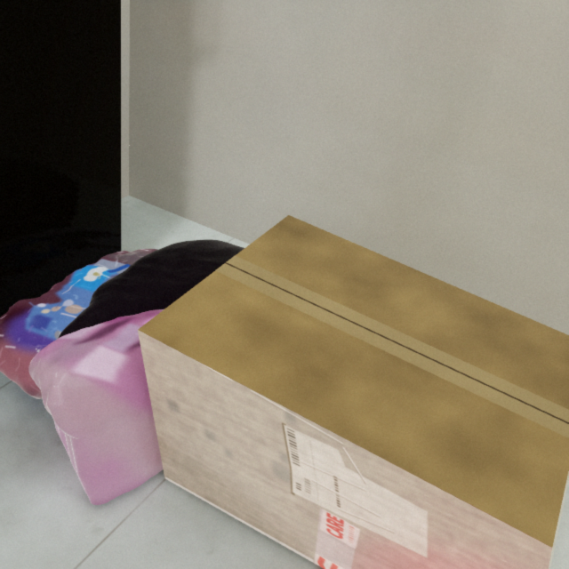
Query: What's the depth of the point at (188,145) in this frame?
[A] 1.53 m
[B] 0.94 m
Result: [A] 1.53 m
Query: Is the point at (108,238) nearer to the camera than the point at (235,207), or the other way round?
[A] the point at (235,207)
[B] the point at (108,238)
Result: [B] the point at (108,238)
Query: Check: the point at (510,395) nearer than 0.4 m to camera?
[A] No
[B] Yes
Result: [A] No
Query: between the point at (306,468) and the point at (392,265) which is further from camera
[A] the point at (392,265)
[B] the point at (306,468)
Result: [A] the point at (392,265)
